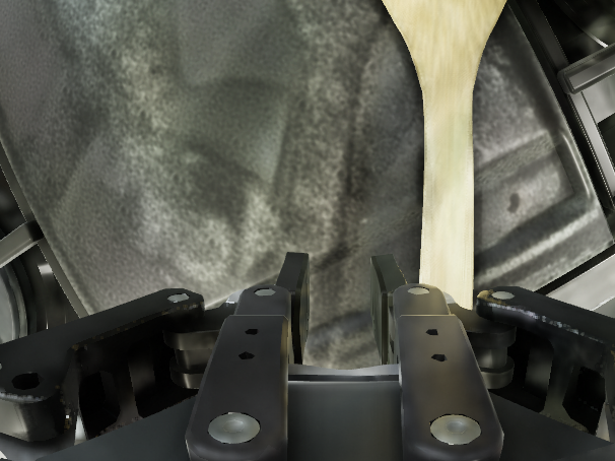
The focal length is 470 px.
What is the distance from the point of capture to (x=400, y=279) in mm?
123

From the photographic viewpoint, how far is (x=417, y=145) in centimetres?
17.5

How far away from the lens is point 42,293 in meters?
0.267

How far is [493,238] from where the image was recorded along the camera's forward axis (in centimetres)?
18.6

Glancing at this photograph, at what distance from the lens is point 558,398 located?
0.273ft

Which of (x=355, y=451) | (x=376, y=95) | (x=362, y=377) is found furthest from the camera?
(x=376, y=95)

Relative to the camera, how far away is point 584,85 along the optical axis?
15.9 centimetres

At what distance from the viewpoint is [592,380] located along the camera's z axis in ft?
0.270

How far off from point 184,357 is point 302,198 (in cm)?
9.6

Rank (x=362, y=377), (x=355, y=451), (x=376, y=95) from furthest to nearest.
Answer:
(x=376, y=95) → (x=362, y=377) → (x=355, y=451)

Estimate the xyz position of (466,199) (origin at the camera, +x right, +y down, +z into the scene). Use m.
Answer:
(0.060, -0.011, 0.171)

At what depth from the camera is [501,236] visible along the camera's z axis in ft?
0.606

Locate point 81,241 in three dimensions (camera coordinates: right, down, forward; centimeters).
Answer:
(-10.5, 0.7, 20.5)

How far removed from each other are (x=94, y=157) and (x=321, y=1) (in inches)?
4.63

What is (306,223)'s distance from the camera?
18.9 centimetres

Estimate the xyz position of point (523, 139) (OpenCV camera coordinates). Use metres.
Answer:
(0.084, -0.034, 0.169)

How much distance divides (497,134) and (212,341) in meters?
0.131

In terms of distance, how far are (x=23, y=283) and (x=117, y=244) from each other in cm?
11.3

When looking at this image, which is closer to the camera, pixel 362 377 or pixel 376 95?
pixel 362 377

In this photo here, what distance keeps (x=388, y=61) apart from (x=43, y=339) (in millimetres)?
147

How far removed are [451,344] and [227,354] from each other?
0.035 m

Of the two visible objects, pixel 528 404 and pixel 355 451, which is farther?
pixel 528 404
